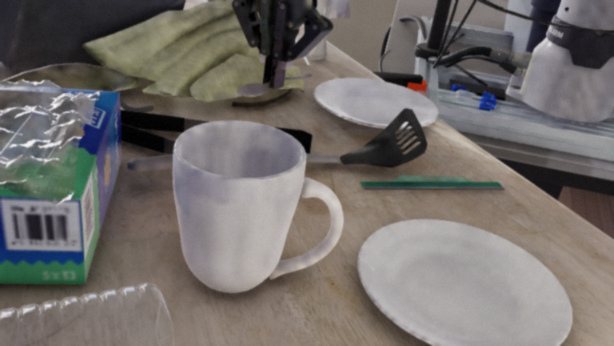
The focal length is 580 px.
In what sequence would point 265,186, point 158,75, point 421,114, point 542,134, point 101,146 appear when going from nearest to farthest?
point 265,186 → point 101,146 → point 158,75 → point 421,114 → point 542,134

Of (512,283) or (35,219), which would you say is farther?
(512,283)

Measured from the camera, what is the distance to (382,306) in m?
0.429

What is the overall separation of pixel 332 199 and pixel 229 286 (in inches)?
3.96

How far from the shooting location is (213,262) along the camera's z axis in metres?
0.418

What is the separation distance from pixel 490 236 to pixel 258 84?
0.323 m

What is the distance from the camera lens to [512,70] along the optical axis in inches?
39.71

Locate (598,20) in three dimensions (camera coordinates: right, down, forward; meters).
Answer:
(0.437, -0.228, 0.874)

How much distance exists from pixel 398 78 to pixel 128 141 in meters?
0.538

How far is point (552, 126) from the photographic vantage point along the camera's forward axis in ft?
3.134

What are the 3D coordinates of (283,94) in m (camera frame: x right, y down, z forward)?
(-0.032, -0.108, 0.803)

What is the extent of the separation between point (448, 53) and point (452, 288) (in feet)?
2.600

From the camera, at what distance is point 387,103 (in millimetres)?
830

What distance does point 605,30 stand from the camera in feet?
2.045

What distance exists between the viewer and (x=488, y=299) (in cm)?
47.4

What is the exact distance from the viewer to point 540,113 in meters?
1.000

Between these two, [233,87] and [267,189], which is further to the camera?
[233,87]
